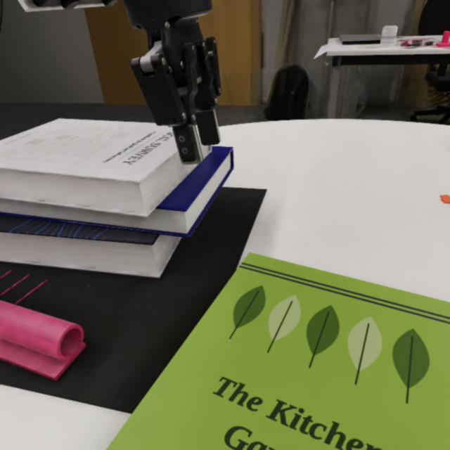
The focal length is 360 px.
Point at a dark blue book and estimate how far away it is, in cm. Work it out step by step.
Location: (26, 238)
Edges: (85, 270), (91, 226)
Apparent span = √((91 − 85)² + (270 − 226)²) = 44 px
True span ≈ 5.1 cm
Depth = focal length × true span / apparent span = 360 × 5.1 / 44 = 41.7 cm
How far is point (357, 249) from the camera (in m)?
0.416
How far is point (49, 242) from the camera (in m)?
0.398
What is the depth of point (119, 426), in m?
0.254
